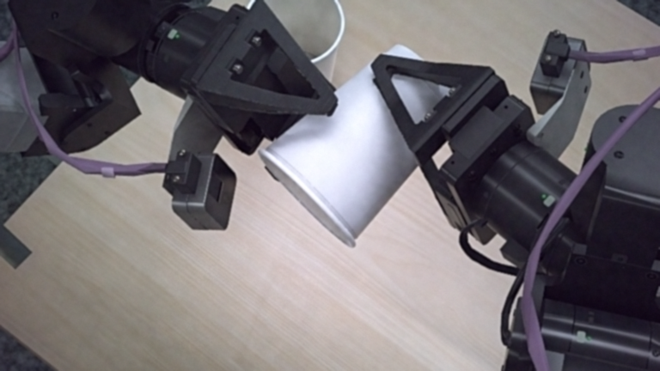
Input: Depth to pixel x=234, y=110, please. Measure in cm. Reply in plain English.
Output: The photo places pixel x=234, y=110 at a depth of 89.4 cm.
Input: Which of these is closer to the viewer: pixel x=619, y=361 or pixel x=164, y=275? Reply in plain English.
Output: Between pixel x=164, y=275 and pixel x=619, y=361, the nearer to the camera turns out to be pixel x=619, y=361.
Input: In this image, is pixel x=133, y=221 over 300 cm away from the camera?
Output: No
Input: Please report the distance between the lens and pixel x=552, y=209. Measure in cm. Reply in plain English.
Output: Pixel x=552, y=209 has a depth from the camera of 80.4 cm.
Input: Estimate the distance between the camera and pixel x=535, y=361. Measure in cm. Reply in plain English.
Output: The estimated depth of pixel x=535, y=361 from the camera is 72.5 cm.
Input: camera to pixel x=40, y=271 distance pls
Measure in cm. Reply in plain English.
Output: The distance between the lens and pixel x=40, y=271 is 125.6 cm.
